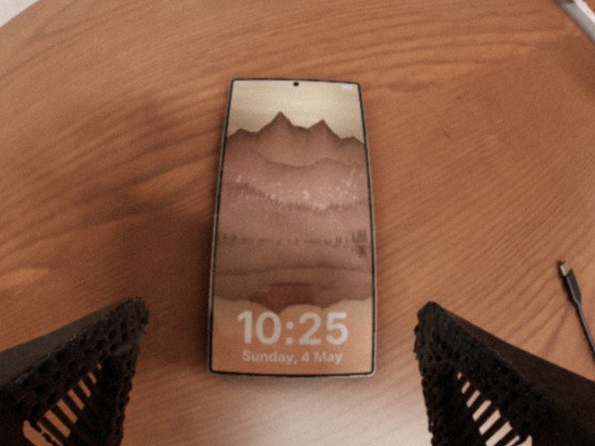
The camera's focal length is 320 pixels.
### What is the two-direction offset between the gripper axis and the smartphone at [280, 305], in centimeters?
left by 0.1 cm, then down by 2.7 cm

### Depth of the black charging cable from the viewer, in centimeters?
roughly 13.5 cm

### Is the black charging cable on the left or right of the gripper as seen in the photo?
right

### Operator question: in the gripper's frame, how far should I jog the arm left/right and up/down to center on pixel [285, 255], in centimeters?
right by 0.1 cm, then down by 1.0 cm

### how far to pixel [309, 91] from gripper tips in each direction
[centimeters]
right by 1.4 cm, then up by 5.8 cm, then forward by 11.5 cm

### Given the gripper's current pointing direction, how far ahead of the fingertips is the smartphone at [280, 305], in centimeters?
roughly 3.5 cm

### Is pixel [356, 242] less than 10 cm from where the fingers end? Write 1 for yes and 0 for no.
1

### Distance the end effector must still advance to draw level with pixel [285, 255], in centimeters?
roughly 5.1 cm

